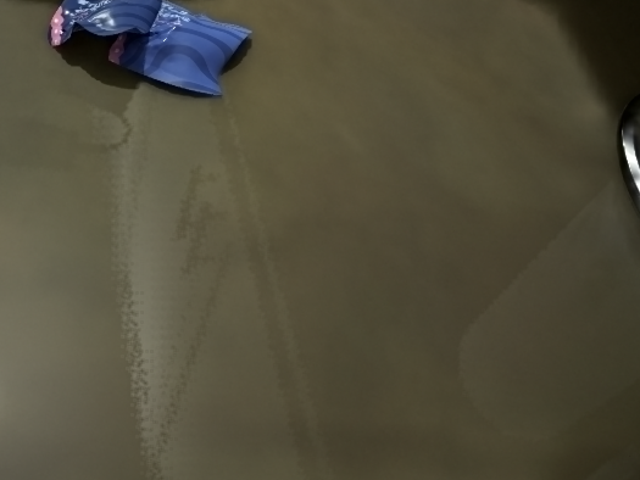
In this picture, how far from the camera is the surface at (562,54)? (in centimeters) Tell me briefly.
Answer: I'd say 65.1cm.
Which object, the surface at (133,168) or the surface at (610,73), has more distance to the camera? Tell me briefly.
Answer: That would be the surface at (610,73).
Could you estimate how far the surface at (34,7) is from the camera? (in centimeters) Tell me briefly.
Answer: Its depth is about 53.1cm.
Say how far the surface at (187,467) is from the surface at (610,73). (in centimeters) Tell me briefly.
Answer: Looks like 44.5cm.
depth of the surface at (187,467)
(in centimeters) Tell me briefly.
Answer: Estimated at 40.4cm.
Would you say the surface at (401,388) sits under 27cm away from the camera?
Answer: no
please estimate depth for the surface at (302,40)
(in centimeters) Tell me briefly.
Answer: It's roughly 58.0cm from the lens.
